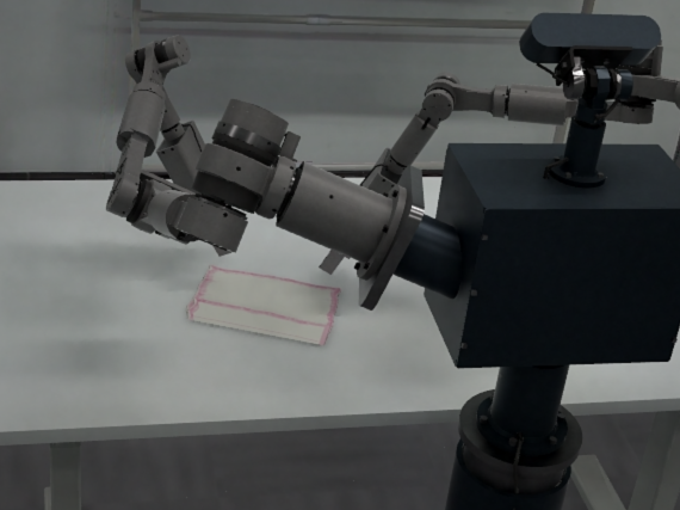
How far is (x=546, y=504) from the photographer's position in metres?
1.682

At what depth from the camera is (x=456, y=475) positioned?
1.722 metres

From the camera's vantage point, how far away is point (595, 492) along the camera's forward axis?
2876 mm

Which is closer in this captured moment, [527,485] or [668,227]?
[668,227]

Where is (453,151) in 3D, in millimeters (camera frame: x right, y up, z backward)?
(134, 122, -1527)

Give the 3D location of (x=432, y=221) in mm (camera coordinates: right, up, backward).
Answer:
(108, 39, -1508)

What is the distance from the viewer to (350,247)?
58.58 inches

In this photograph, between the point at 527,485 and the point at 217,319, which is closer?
the point at 527,485

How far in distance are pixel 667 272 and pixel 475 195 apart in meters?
0.253

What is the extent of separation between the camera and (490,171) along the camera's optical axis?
4.892 ft

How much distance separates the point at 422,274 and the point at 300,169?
187 millimetres

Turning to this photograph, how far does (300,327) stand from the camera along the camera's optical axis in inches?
80.37

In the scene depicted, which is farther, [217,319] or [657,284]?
[217,319]

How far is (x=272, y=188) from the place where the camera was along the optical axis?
4.791ft

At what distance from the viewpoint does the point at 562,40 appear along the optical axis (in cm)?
143.5

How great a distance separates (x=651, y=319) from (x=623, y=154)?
20.1cm

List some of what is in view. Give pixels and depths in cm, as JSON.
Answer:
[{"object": "white dish cloth", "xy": [241, 301], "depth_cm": 209.4}, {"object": "whiteboard", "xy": [180, 17], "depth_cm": 337.5}]

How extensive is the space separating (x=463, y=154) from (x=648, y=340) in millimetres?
317
